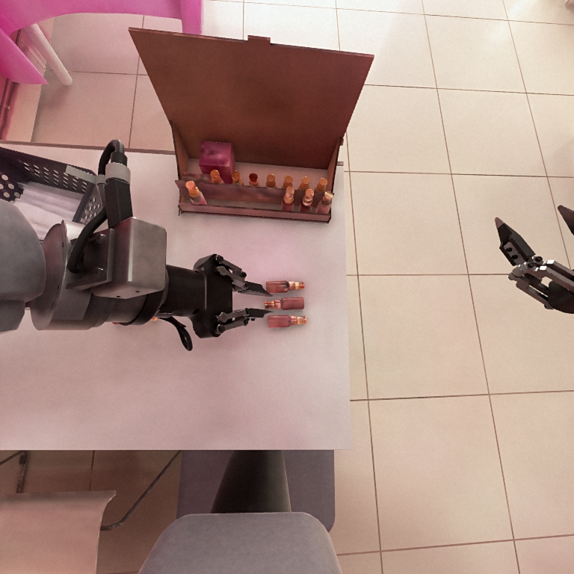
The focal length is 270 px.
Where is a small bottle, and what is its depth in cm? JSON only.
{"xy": [291, 306], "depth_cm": 39.7}
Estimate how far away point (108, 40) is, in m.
1.424
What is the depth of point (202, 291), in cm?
26.4
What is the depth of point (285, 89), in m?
0.315
